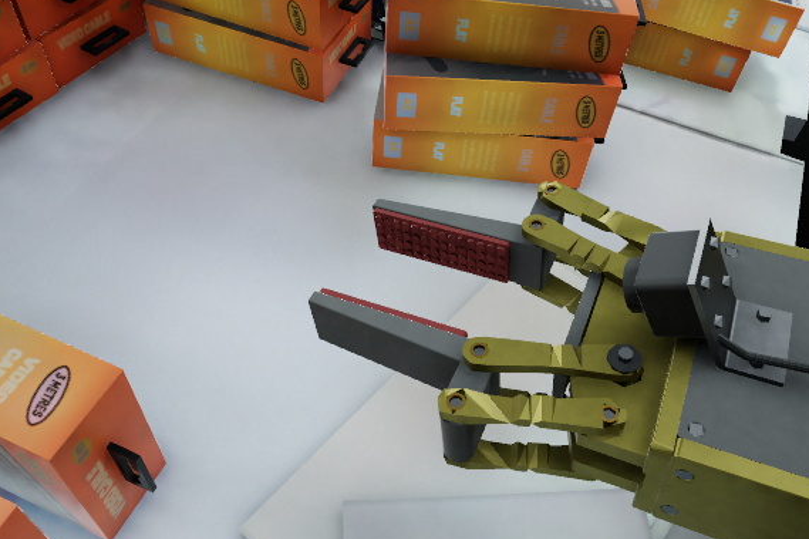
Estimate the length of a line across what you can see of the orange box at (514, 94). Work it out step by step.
True span ≈ 15.8 cm
Opposite edges: (383, 87), (616, 101)
Span in the image = √((616 - 383)² + (101 - 87)²) = 233 px
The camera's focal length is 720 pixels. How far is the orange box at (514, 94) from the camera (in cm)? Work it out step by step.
Distance = focal length · true span / span in the image = 720 · 15.8 / 233 = 48.8 cm
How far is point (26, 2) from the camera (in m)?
0.518
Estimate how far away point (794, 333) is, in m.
0.221
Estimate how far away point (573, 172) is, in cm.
53.8
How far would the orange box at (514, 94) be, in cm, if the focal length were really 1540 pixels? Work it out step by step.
Distance = focal length · true span / span in the image = 1540 · 15.8 / 233 = 104.4 cm
